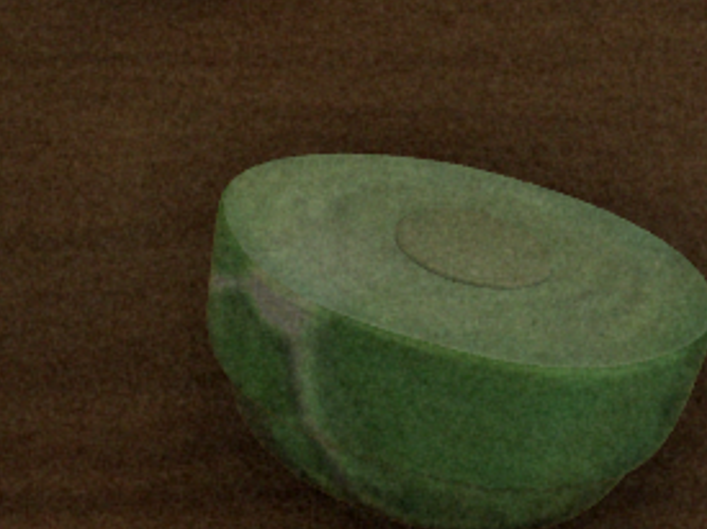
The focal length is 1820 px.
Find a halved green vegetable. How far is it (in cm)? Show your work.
Location: (505, 407)
Endpoints: (209, 280), (680, 414)
Apparent size = √((680 − 209)² + (414 − 280)²) = 490 px
Physical size ≈ 5.5 cm
Distance from the camera = focal length × physical size ÷ apparent size = 1820 × 5.5 ÷ 490 = 20.4 cm
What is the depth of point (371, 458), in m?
0.20
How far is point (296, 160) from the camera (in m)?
0.23
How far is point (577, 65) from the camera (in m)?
0.28
